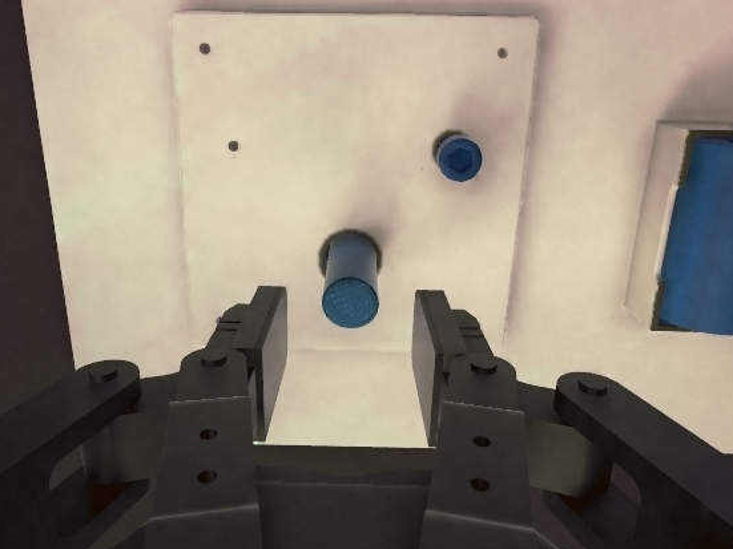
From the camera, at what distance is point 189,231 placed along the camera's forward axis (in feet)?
0.66

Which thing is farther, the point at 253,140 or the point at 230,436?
the point at 253,140

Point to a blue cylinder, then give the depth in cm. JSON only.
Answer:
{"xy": [343, 275], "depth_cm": 16.7}

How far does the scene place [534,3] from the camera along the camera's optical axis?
0.616 ft

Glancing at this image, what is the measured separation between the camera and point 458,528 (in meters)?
0.07

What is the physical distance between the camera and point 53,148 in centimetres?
19.9

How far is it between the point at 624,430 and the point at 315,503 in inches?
1.98

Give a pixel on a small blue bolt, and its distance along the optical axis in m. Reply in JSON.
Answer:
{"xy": [460, 153], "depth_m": 0.180}

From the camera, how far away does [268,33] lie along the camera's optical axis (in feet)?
0.59

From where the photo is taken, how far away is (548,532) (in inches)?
10.52

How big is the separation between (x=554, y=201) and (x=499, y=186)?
0.02 meters

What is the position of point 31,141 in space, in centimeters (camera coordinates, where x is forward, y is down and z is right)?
(20.5, -4.6, -11.5)

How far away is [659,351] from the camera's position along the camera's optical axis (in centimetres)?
23.0

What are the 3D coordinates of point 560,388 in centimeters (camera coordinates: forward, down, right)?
(10.8, 2.0, 3.4)

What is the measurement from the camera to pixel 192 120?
189mm

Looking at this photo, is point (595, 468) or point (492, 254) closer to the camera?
point (595, 468)

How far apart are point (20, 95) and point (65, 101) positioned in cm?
1.9

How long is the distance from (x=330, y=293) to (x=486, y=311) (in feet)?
0.23

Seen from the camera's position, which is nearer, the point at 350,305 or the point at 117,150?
the point at 350,305
